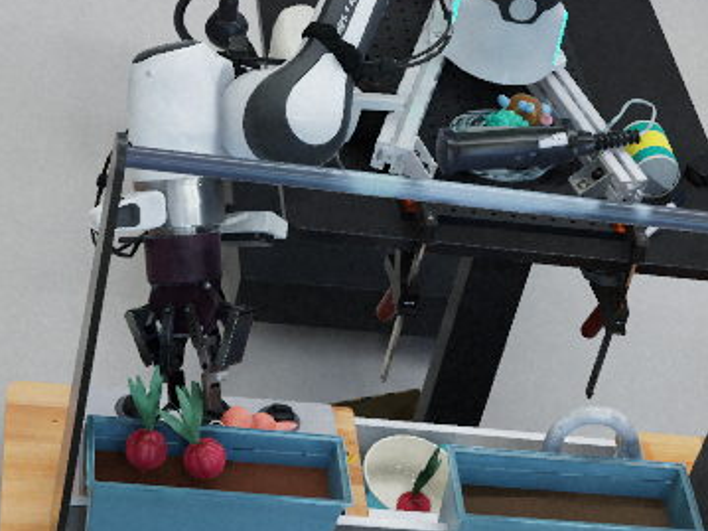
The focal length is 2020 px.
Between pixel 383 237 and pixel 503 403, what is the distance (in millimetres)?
989

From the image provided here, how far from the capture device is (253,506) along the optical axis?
1982 mm

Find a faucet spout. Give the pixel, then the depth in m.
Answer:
(600, 415), 2.097 m

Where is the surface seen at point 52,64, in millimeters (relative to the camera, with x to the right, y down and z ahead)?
(-570, -380, 3824)

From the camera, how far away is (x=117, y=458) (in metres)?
2.019

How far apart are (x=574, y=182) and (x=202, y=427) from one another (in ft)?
2.320

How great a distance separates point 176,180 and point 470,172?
2.144ft

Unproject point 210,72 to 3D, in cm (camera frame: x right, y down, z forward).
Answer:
(-13.9, -18.7, 195.7)

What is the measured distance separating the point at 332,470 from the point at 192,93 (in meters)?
0.414

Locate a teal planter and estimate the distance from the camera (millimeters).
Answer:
[622,526], 2046 millimeters

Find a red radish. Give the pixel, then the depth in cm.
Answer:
(196,456), 199.7 cm

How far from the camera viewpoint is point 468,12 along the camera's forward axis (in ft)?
8.440

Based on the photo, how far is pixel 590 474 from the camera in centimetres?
212.1

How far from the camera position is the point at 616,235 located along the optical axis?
8.114 feet

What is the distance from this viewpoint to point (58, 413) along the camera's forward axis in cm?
225.1

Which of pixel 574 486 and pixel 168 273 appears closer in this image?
pixel 168 273

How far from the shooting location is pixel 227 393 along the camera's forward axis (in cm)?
319.6

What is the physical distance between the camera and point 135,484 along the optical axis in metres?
1.949
